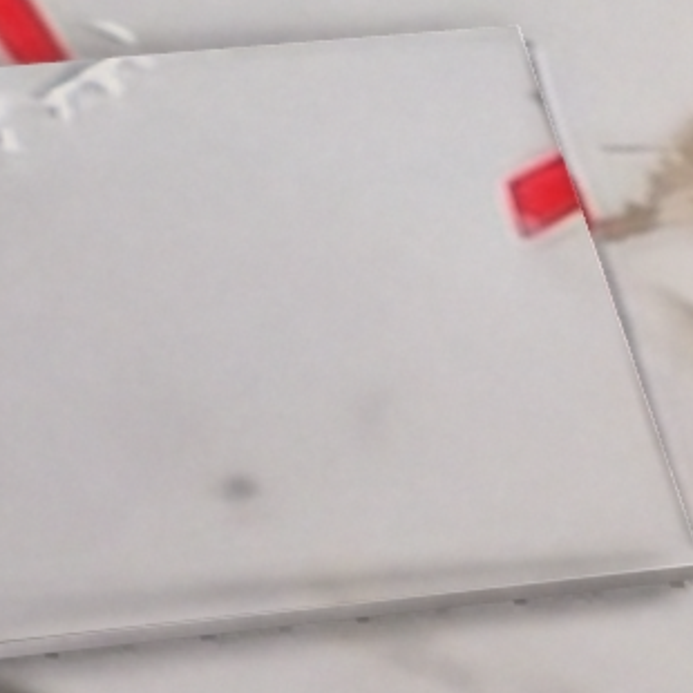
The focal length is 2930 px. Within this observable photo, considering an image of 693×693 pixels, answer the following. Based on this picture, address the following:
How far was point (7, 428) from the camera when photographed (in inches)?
13.16

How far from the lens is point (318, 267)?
35.5 centimetres

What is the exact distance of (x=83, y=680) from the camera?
0.315 meters

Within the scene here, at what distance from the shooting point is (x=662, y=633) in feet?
1.065

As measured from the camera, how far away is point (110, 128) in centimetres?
36.8

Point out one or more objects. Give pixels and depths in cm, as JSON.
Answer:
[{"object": "small square panel", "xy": [106, 320], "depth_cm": 34.6}]

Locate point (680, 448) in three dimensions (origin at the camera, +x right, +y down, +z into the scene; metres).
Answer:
(0.039, 0.012, 0.343)

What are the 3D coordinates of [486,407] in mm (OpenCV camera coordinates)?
(16, 7, 341)

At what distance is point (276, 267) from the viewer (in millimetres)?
354

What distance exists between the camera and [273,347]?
34.5 cm

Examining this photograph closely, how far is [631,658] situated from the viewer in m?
0.322
